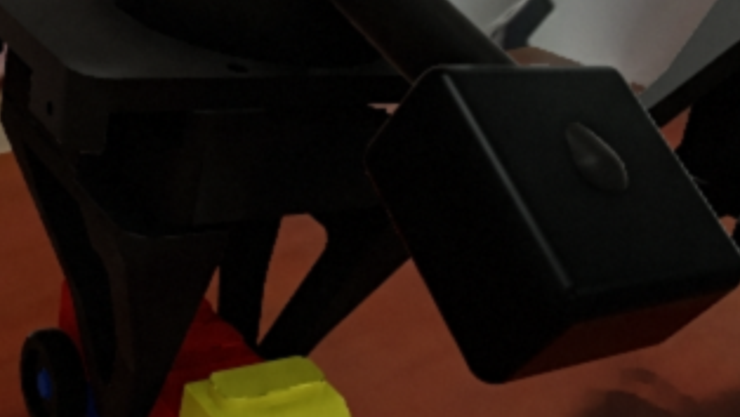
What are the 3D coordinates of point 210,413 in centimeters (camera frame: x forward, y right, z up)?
(21.4, -3.2, -4.2)

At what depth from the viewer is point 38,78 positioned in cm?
17.7

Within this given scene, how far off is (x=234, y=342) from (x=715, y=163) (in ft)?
0.496

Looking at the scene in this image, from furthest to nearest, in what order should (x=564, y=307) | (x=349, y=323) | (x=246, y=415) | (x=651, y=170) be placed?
(x=349, y=323)
(x=246, y=415)
(x=651, y=170)
(x=564, y=307)

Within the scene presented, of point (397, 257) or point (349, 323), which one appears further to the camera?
point (349, 323)

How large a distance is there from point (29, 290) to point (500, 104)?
0.248m

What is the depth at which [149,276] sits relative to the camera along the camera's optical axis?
191mm

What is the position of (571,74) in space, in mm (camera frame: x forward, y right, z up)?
(162, 30, 20)

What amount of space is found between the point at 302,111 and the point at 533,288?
72mm

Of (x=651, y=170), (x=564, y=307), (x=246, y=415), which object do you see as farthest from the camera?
(x=246, y=415)

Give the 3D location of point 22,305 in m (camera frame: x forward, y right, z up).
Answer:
(0.345, -0.115, -0.032)

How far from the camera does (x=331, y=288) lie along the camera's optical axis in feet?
0.765

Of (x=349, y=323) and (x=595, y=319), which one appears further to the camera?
(x=349, y=323)

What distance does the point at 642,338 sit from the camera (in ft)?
0.515

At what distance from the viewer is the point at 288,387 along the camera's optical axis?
222 millimetres

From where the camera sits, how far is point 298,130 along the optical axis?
0.643 ft

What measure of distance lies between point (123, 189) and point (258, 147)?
0.028 meters

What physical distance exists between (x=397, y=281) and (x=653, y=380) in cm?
10.4

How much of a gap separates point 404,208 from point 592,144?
2.8cm

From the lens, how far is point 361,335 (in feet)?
1.237

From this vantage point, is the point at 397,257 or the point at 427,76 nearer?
the point at 427,76

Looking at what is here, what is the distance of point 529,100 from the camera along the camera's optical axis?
15.2cm

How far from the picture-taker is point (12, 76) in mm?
220
